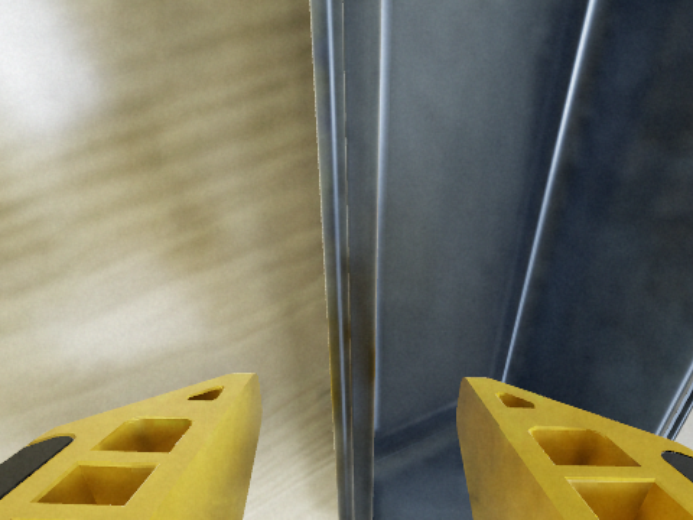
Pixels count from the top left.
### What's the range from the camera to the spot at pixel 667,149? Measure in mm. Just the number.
121

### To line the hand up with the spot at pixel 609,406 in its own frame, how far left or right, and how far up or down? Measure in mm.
right by 95; down by 57

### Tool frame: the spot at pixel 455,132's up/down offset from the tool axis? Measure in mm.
up by 42

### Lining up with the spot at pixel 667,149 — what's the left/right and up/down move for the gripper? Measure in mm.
right by 85; up by 38

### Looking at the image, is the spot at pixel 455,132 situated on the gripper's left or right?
right

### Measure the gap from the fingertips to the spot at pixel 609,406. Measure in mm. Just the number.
121

